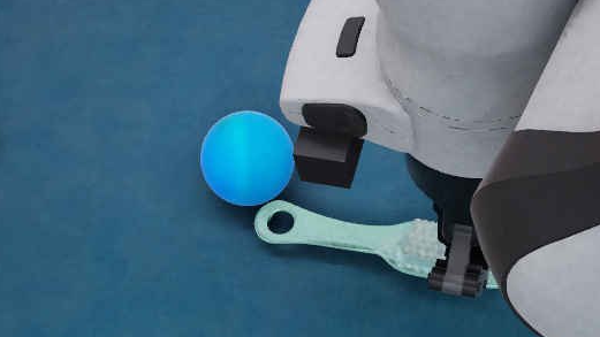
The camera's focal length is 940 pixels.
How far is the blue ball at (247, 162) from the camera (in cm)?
60.0
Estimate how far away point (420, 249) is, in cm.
58.4
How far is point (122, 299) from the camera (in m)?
0.631
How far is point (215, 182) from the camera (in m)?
0.610
